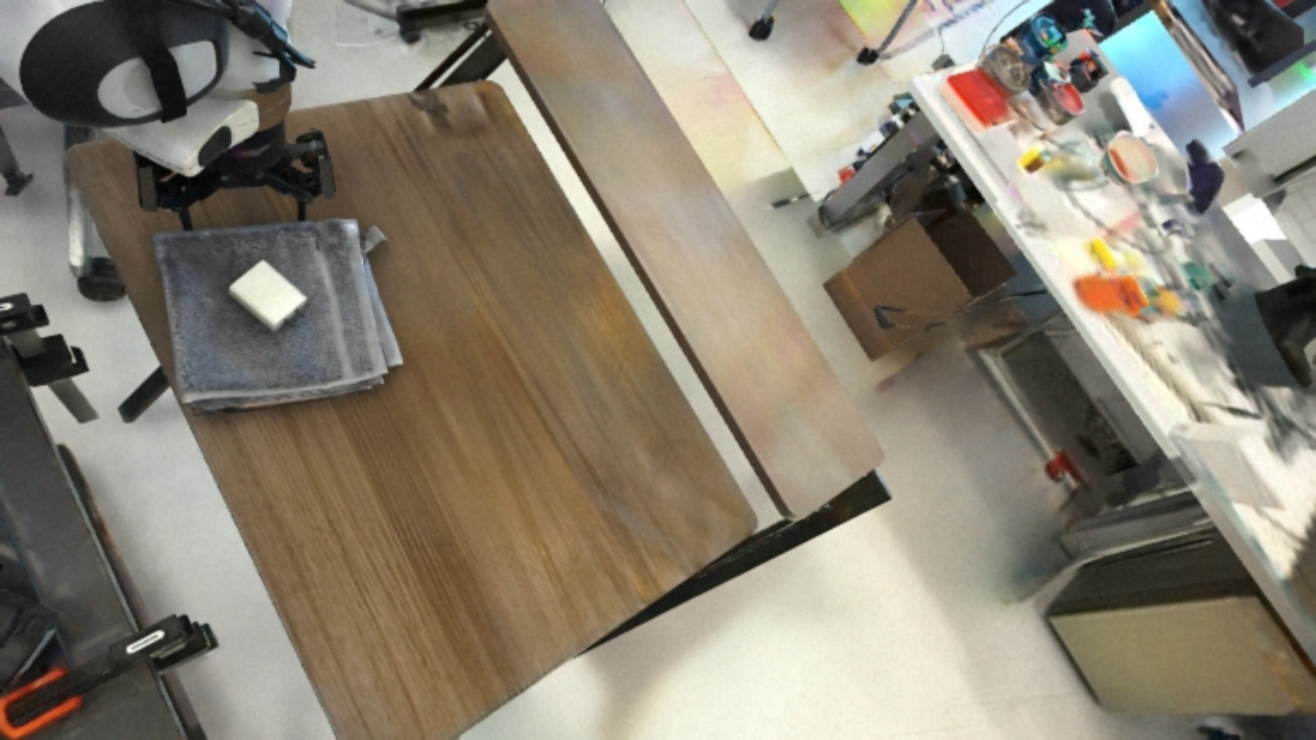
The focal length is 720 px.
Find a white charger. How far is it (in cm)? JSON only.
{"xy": [269, 293], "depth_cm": 62.5}
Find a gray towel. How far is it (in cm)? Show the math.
Pixel: (227, 353)
Opposite edges: (267, 224), (290, 405)
Span in pixels = sqrt((290 - 267)^2 + (405 - 224)^2) = 182 px
Physical span ≈ 17.3 cm
Distance from the camera = focal length * physical span / span in pixels = 720 * 17.3 / 182 = 68.4 cm
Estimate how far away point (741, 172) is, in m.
2.048
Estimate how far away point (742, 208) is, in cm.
199.5
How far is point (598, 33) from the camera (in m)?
0.815
